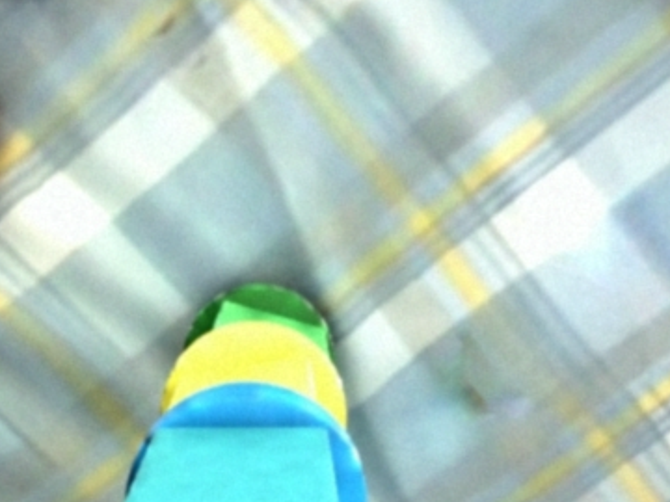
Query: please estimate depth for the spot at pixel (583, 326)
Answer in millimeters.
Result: 207 mm
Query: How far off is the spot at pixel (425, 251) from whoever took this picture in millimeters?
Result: 201 mm
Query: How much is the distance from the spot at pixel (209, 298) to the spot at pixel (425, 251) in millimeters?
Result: 65 mm
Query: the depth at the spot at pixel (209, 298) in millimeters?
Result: 198 mm
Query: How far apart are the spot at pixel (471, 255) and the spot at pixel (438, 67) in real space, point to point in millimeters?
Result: 54 mm
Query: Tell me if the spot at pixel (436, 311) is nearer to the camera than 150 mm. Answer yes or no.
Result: no
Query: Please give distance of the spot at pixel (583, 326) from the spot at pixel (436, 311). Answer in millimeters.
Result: 44 mm
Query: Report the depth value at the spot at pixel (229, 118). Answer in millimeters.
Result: 190 mm
